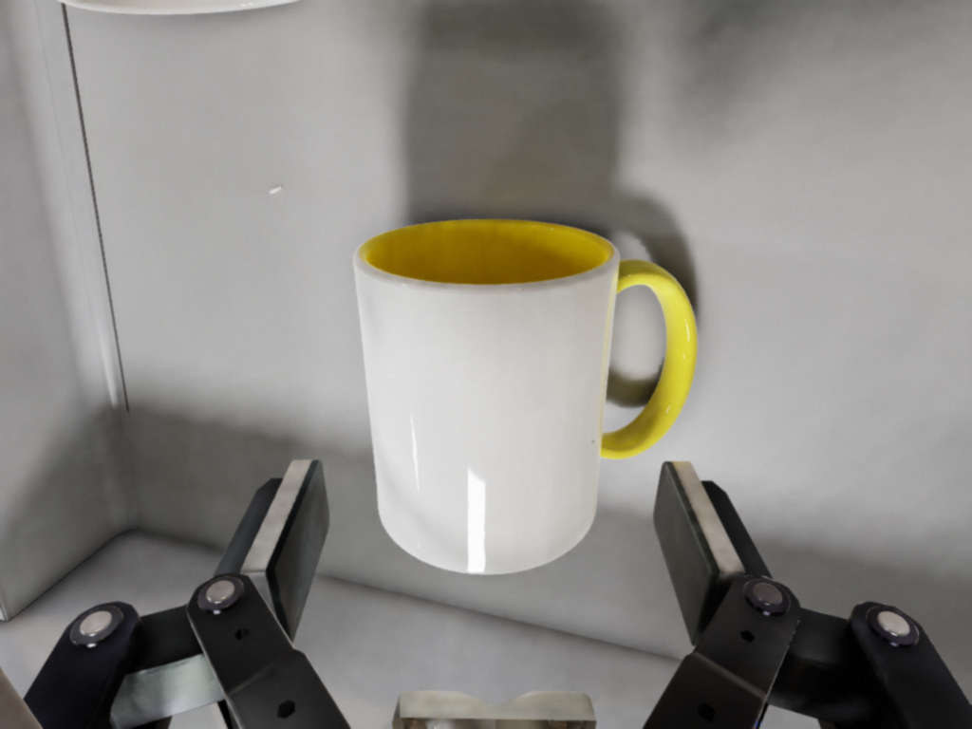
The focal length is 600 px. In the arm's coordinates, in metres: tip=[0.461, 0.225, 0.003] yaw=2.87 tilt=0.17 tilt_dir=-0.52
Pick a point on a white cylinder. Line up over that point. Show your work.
White cylinder: pixel (469, 457)
Going straight down, the gripper lands at: (494, 447)
Gap right in the image: about -0.007 m
Gap up in the image: about -0.004 m
Image right, in the arm's axes = (cos(yaw), sin(yaw)) = (cos(2.87), sin(2.87)) = (-0.963, 0.268)
Image up, in the arm's axes = (-sin(yaw), cos(yaw)) = (-0.268, -0.963)
Move = gap right * image right + gap up * image up = -0.007 * (-0.963, 0.268) + (-0.004) * (-0.268, -0.963) = (0.008, 0.002) m
New position = tip + move = (0.461, 0.225) + (0.008, 0.002) = (0.469, 0.227) m
Length of the move = sqrt(0.008^2 + 0.002^2) = 0.008 m
Lined up already (within 0.02 m)? 0.008 < 0.02, so yes
